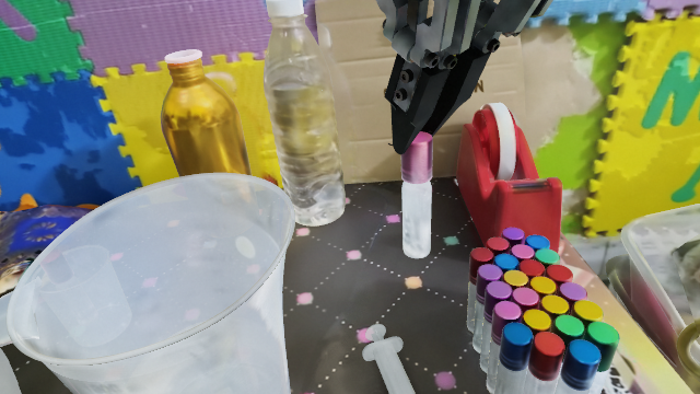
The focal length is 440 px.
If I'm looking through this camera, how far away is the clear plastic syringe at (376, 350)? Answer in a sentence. From the lens, the clear plastic syringe at (376, 350) is about 12.9 inches away.
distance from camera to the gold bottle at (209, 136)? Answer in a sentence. Seen from the camera, the gold bottle at (209, 136) lies at a depth of 16.5 inches.
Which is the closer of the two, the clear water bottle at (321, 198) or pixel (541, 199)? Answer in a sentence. From the camera's viewpoint, the closer of the clear water bottle at (321, 198) and pixel (541, 199) is pixel (541, 199).
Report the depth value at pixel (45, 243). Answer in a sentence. The depth of pixel (45, 243) is 18.2 inches.
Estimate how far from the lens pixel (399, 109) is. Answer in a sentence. From the viewpoint of this photo, pixel (399, 109) is 8.3 inches away.
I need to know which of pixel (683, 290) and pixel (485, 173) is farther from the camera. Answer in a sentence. Between pixel (683, 290) and pixel (485, 173), the one lying at greater depth is pixel (683, 290).
